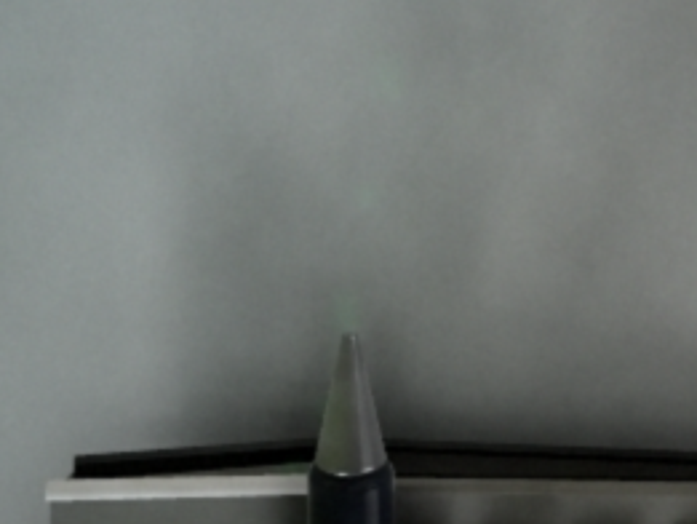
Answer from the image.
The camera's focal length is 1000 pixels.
Depth of the spot at pixel (263, 517) from the viewer?
[a] 153 millimeters
[b] 76 millimeters
Answer: a
i need the depth for the dark pen located at (351, 458)
[a] 210 millimeters
[b] 140 millimeters
Answer: b
From this vantage point, how far off is the spot at pixel (108, 295)?
[a] 97 millimeters
[b] 55 millimeters
[c] 31 millimeters
[d] 172 millimeters
Answer: d
